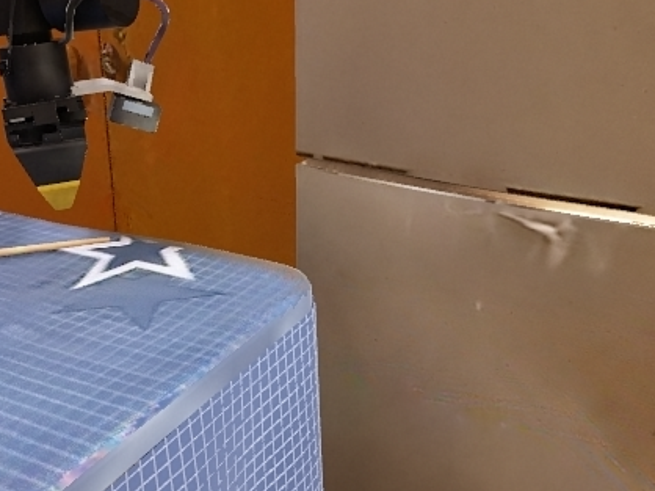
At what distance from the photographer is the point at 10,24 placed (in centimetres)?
65.6

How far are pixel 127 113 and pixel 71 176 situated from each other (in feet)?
0.238

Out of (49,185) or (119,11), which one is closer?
(119,11)

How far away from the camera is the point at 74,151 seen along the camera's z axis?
0.694m

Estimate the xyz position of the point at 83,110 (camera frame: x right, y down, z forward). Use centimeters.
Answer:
(-20.9, -11.6, 70.1)

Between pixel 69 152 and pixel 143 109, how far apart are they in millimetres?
74

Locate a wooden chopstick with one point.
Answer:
(3,253)

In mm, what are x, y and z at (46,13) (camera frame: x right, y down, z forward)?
(-225, -186, 653)

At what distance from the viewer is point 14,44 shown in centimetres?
68.5

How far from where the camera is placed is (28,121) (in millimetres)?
698

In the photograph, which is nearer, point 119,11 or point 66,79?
point 119,11

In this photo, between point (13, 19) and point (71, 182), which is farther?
point (71, 182)

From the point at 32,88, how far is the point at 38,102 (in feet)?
0.041

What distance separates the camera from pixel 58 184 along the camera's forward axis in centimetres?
69.8

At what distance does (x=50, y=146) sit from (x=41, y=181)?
30 mm

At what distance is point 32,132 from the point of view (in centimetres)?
69.0

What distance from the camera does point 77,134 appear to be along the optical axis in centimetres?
69.6

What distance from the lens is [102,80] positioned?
28.65 inches
